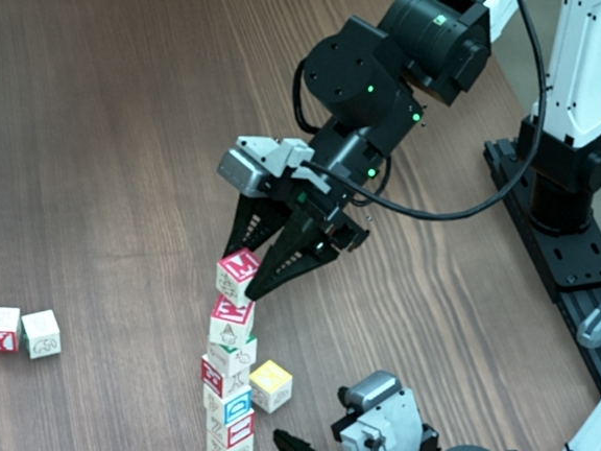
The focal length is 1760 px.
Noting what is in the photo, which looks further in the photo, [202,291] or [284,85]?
[284,85]

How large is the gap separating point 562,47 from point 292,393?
1.365 feet

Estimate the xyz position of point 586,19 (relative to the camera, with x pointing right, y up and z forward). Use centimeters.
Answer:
(26.3, 18.9, 161.2)

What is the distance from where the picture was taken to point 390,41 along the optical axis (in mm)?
1348

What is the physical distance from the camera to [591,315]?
172.2 centimetres

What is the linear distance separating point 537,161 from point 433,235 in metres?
0.167

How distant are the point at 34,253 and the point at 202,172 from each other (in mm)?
213

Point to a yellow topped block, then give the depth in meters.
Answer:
[271, 397], 1.650 meters

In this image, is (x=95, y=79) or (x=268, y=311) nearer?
(x=268, y=311)

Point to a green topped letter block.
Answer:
(243, 357)

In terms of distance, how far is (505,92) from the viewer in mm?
2030

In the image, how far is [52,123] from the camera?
1.955 m

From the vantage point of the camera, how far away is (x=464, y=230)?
1.861m

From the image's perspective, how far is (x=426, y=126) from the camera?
6.494 feet

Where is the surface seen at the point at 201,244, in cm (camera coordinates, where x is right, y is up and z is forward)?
(-10.3, -2.0, 182.7)

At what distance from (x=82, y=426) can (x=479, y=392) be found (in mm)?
381

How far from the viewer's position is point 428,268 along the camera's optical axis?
1.817m

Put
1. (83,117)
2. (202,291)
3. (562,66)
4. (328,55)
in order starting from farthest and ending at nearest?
(83,117) → (202,291) → (562,66) → (328,55)

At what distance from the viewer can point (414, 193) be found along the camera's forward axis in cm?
189.8
